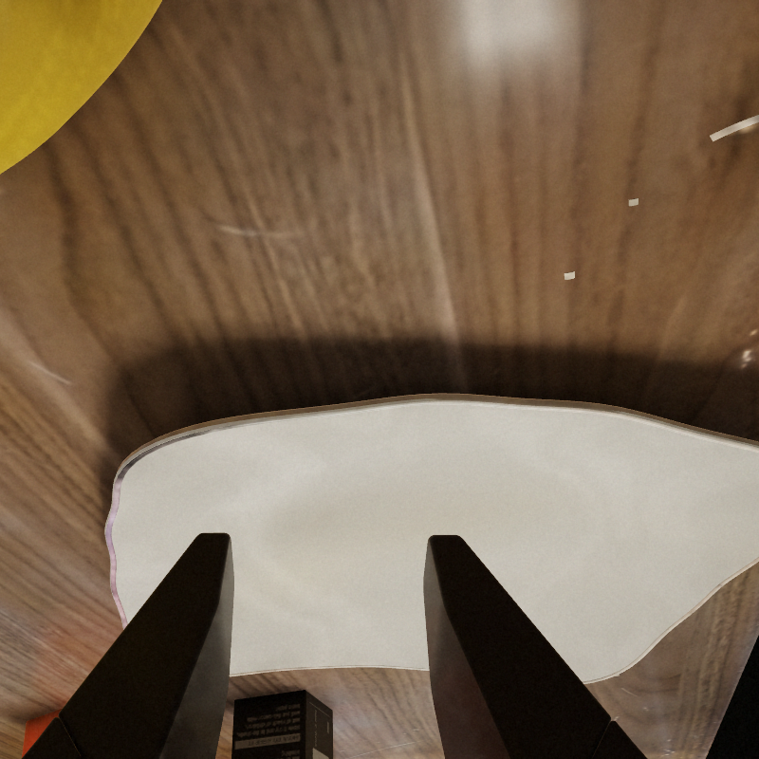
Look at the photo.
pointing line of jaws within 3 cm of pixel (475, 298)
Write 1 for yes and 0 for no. 0
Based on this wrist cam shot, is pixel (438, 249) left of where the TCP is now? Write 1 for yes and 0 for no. 0
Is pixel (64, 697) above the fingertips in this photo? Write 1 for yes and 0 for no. 0
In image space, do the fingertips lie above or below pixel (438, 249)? below
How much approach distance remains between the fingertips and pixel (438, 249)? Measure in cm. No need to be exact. 11 cm
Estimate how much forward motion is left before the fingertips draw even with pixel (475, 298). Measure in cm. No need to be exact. 11 cm
